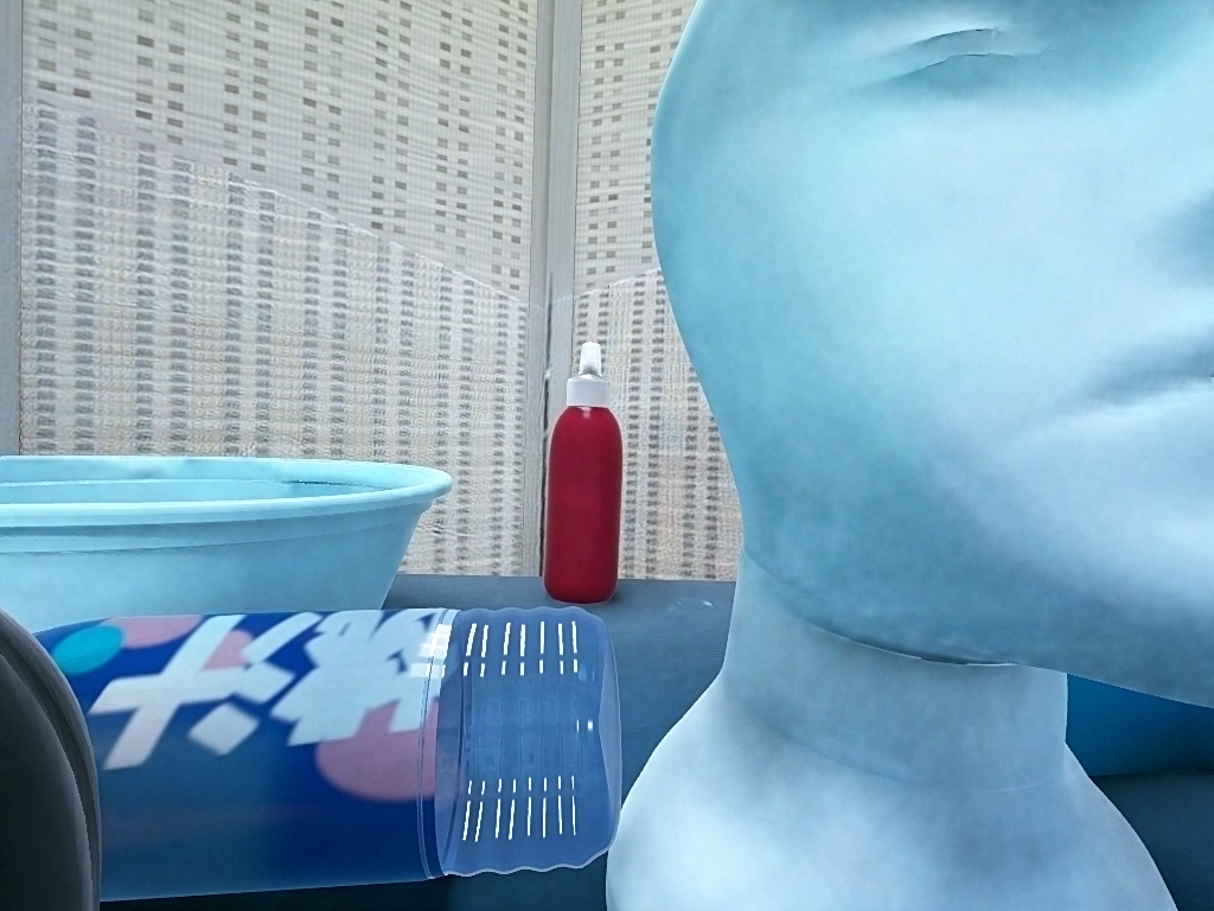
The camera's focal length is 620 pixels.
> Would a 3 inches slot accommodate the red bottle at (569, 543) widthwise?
Yes.
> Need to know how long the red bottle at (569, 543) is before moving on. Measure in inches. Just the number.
5.4
